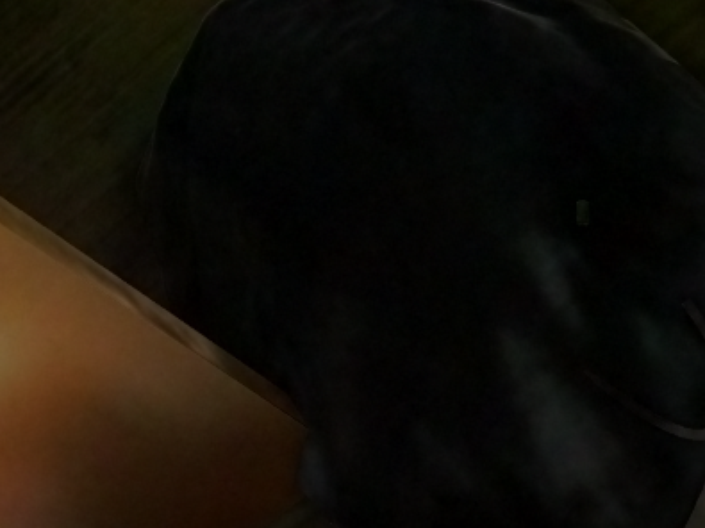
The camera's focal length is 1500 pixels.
What's the distance from my viewpoint to pixel x=52, y=84?
A. 141.9 cm
B. 304.2 cm
C. 96.9 cm
D. 207.8 cm
A.
Work out how much farther pixel x=247, y=523 lies from the camera than the rucksack seen at x=577, y=206 does.
A. 28.5 cm
B. 15.5 cm
C. 52.4 cm
D. 96.2 cm
B.
Between pixel x=99, y=113 and pixel x=607, y=289, what's closest to the camera?
A. pixel x=99, y=113
B. pixel x=607, y=289
B.
How far is pixel x=347, y=222 from me, looking through this camera?
A. 95.1 cm
B. 369.4 cm
C. 728.0 cm
D. 187.4 cm
A.
At what distance from the camera does pixel x=179, y=516 appear?
A. 102.1 cm
B. 57.1 cm
A.
I want to know how far pixel x=445, y=518 is from the camera.
A. 95.0 cm
B. 200.7 cm
A.
